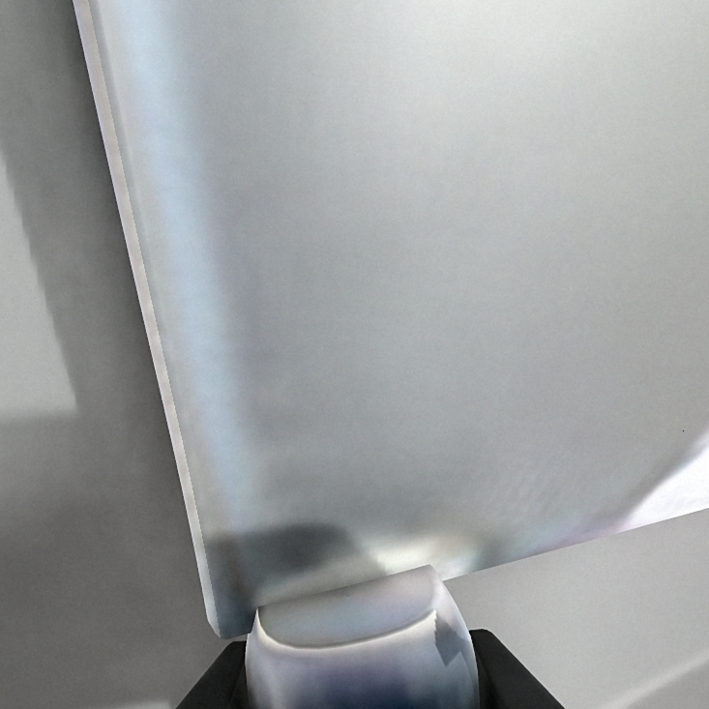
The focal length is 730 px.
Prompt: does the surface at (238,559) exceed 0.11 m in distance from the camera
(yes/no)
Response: No

